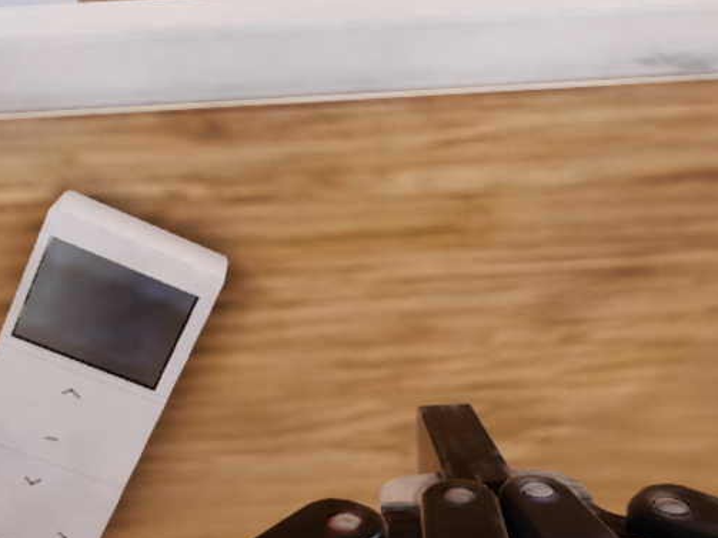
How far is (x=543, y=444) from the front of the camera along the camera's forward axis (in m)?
0.216

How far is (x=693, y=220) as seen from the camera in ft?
0.636

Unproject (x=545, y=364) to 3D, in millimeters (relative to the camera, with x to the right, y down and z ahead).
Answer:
(49, 25, 206)

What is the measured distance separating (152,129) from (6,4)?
1.809ft

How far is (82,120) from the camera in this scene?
172mm

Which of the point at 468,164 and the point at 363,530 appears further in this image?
the point at 468,164

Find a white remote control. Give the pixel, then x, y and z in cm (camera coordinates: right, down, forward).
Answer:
(126,276), at (-5.2, 0.2, 17.1)

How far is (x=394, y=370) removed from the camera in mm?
203

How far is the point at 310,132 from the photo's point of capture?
17.7 cm

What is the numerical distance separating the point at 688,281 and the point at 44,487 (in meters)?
0.169

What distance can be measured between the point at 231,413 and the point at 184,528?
40 millimetres

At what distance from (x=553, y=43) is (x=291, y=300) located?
0.087 meters

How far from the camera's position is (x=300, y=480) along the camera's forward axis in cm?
21.4

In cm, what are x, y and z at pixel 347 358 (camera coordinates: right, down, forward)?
(-0.3, 2.3, 20.1)

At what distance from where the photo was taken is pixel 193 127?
0.175 meters

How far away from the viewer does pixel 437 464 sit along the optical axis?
142mm

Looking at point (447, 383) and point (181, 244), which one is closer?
point (181, 244)

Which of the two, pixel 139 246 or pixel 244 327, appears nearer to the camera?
pixel 139 246
